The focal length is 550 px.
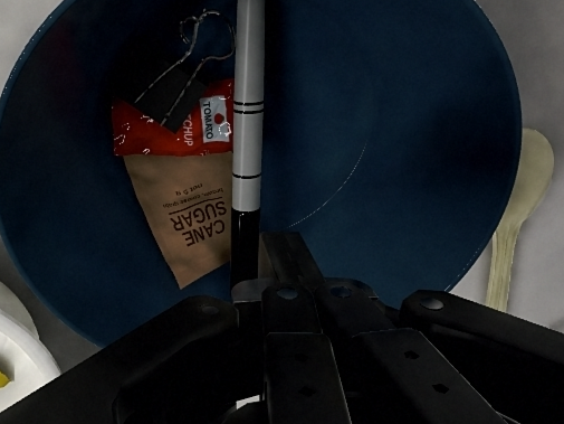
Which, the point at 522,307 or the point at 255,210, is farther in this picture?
the point at 522,307

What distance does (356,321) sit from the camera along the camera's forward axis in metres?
0.117

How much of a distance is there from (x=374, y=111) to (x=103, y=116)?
4.51 inches

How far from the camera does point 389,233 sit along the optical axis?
0.805ft

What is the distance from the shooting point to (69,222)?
0.212 metres

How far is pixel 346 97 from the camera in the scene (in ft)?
0.793

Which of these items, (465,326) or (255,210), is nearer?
(465,326)

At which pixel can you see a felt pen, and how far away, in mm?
(246, 178), 223 mm

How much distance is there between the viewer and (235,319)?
0.117m

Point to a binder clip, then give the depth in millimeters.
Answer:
[161, 85], 214 millimeters

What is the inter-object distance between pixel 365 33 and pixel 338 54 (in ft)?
0.057

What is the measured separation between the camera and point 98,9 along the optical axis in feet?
0.524

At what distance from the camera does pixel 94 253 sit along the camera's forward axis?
0.732 feet

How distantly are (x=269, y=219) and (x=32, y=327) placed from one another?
12.8cm

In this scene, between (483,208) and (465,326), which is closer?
(465,326)

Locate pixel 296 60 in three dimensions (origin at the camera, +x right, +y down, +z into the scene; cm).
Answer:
(0.5, -6.1, 22.8)

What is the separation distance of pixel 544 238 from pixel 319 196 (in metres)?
0.123

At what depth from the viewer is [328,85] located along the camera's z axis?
0.777 ft

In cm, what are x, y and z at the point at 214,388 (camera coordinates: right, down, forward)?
(-1.5, 3.9, 12.0)
